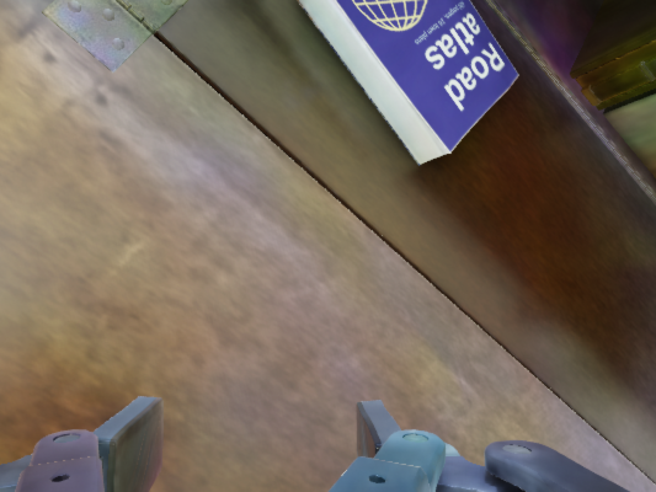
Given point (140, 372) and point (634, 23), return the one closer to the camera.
point (140, 372)
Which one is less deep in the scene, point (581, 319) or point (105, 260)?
point (105, 260)
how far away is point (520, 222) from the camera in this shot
0.373 m
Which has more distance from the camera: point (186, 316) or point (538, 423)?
point (538, 423)
